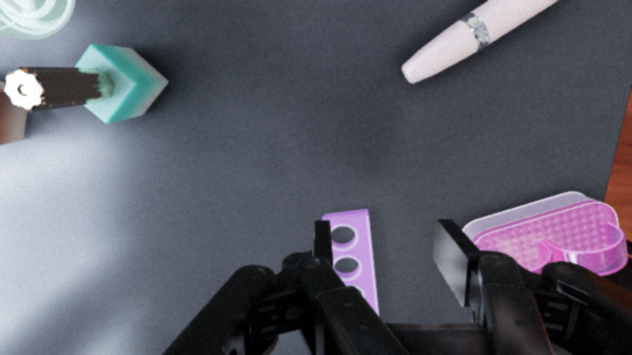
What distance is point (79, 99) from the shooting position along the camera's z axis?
0.483ft

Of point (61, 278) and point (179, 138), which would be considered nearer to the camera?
point (179, 138)

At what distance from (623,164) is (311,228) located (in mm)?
1102

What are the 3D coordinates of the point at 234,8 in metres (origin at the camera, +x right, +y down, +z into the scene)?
(-0.043, -0.090, 0.194)

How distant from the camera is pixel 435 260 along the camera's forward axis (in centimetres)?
16.8

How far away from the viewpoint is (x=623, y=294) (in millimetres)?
104

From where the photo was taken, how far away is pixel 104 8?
0.195 meters

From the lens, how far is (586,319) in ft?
0.389

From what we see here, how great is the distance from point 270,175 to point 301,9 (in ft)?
0.307

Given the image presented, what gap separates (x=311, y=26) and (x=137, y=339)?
0.777ft

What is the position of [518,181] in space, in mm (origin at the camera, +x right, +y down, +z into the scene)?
(121, 3, 219)

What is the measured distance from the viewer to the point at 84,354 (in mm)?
259

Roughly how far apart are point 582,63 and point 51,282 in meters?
0.349

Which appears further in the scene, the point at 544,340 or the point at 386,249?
the point at 386,249

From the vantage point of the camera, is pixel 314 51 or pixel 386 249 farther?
pixel 386 249

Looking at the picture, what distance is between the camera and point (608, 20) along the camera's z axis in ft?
0.633

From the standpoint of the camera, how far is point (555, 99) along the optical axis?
0.672 ft

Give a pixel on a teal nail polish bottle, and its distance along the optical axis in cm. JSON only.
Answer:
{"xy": [128, 75], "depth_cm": 16.9}
